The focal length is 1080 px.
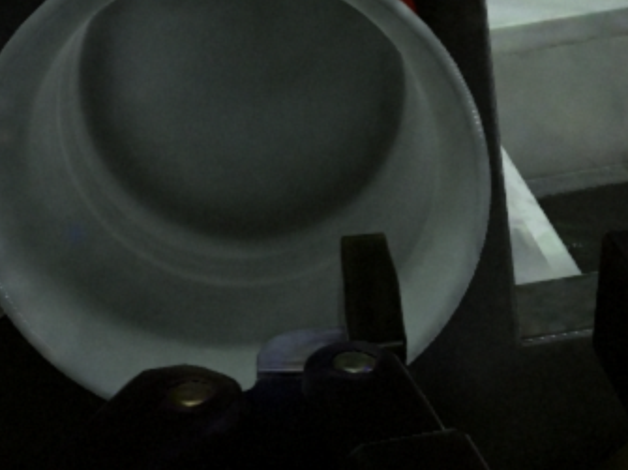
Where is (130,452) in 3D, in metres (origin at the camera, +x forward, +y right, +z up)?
(0.109, -0.018, -0.022)

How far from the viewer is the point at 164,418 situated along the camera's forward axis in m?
0.114

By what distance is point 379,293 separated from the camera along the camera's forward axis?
146mm

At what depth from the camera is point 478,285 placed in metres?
0.301

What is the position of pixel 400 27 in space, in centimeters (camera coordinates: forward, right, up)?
(18.3, 1.5, 3.5)

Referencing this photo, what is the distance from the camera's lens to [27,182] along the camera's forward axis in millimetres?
205

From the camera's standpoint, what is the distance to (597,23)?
77.0 centimetres

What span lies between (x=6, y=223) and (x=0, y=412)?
13.0 centimetres

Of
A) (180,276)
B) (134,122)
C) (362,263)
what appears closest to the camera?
(362,263)

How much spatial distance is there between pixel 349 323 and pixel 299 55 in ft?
0.458

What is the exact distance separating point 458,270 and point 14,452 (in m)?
0.173

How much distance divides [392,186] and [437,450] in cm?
15.7

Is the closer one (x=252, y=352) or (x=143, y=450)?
(x=143, y=450)

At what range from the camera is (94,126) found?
26.9 cm

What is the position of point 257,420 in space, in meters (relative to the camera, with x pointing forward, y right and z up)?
(0.122, -0.006, -0.021)

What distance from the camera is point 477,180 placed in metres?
0.191

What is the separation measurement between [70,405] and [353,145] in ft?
0.368

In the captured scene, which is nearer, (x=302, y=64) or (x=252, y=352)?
(x=252, y=352)

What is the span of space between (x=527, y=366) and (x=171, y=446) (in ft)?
0.710

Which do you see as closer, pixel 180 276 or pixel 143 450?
pixel 143 450

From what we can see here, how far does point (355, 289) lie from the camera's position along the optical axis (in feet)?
0.486

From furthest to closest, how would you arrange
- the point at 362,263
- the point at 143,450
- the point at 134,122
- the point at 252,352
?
the point at 134,122 > the point at 252,352 > the point at 362,263 > the point at 143,450

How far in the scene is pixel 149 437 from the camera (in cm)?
11.1
